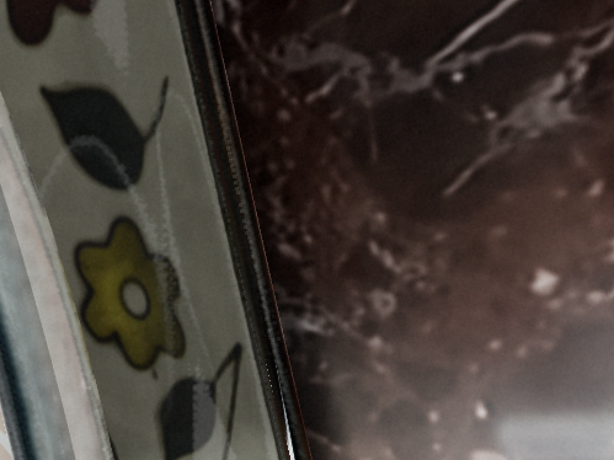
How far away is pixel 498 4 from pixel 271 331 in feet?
0.221

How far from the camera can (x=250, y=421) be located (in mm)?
163

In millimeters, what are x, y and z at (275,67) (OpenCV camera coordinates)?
(-7, -32, 166)

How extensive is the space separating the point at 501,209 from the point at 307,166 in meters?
0.038

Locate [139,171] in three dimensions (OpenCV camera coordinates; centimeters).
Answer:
(-3.5, -1.2, 16.8)

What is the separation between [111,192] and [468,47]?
7.7cm

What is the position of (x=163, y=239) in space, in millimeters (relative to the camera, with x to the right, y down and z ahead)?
(-30, 2, 168)

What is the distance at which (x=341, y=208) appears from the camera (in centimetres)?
16.6

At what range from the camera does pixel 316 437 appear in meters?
0.179

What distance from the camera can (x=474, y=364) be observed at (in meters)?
0.161

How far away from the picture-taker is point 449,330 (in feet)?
0.531

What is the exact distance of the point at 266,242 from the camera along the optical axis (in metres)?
0.175

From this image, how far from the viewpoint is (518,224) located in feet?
0.501

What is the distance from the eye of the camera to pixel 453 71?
152mm

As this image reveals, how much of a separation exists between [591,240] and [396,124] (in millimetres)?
39

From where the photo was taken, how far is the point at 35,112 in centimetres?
18.1
